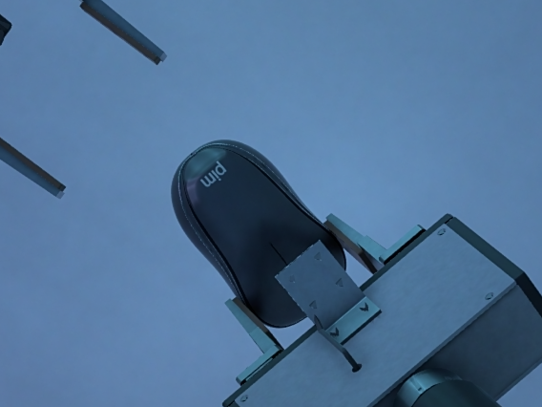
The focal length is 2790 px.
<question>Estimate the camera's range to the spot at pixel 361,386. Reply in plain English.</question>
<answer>It's 4.1ft away.</answer>
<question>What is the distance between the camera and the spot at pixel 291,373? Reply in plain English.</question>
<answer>Roughly 4.3ft from the viewpoint.</answer>
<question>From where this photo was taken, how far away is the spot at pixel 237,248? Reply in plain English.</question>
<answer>That's 4.5ft.</answer>
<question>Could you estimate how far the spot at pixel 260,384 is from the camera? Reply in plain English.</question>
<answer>I'd say 4.3ft.</answer>
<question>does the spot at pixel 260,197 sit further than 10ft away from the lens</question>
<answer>no</answer>
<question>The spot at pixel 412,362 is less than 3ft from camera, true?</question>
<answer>no</answer>
